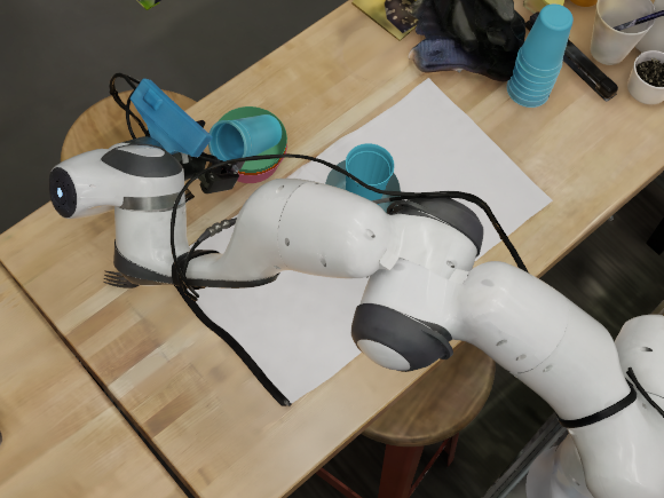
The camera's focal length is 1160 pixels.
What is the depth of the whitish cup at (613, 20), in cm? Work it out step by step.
True size: about 9.5 cm
Edge pixels: (596, 4), (637, 42)
Size in the image = sqrt((637 - 596)^2 + (42 - 4)^2) = 56 px
Depth = focal length * true size / size in the image = 1160 * 9.5 / 56 = 196.8 cm
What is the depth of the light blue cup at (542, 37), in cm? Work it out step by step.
True size: about 6.5 cm
Edge pixels: (530, 32), (565, 49)
Size in the image = sqrt((565 - 530)^2 + (49 - 32)^2) = 39 px
Depth = focal length * true size / size in the image = 1160 * 6.5 / 39 = 193.3 cm
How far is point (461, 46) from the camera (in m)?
1.990
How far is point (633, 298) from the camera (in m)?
2.990
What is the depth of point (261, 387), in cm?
172.7
